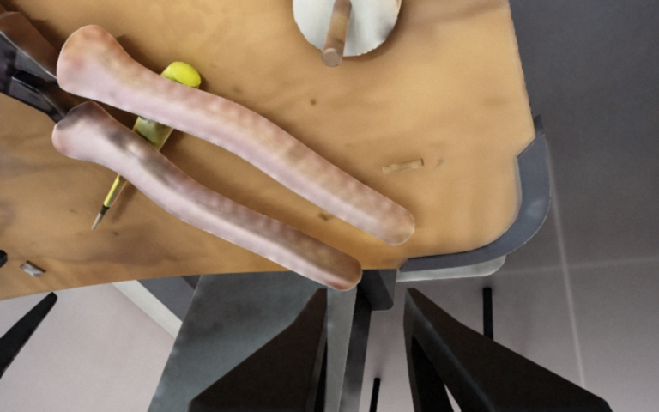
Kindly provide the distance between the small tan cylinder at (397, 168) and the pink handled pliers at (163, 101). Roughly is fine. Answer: 9 cm
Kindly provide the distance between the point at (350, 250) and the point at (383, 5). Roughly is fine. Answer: 13 cm
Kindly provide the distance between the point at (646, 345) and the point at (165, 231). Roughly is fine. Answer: 127 cm
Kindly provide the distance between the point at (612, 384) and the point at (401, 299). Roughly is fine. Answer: 63 cm
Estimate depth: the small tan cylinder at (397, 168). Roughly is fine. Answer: 20 cm
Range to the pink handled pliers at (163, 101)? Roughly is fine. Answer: 17 cm
